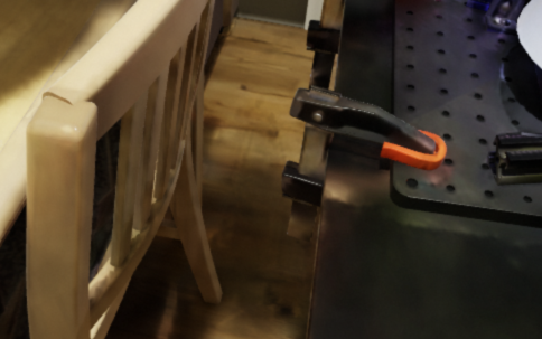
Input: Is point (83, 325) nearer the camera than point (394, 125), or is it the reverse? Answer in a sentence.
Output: Point (394, 125) is closer.
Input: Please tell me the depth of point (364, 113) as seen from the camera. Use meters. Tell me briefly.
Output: Maybe 0.468 meters.
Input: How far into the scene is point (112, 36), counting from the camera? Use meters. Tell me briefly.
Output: Close to 0.418 meters.
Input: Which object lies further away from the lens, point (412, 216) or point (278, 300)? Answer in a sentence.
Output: Point (278, 300) is the more distant one.
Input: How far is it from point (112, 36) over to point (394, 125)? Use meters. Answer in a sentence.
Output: My estimate is 0.194 meters.
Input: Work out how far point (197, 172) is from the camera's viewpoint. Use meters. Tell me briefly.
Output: Estimated at 1.231 meters.
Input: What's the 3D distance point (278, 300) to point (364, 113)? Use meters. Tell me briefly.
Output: ~0.908 meters
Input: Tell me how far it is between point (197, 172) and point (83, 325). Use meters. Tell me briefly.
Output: About 0.690 meters.
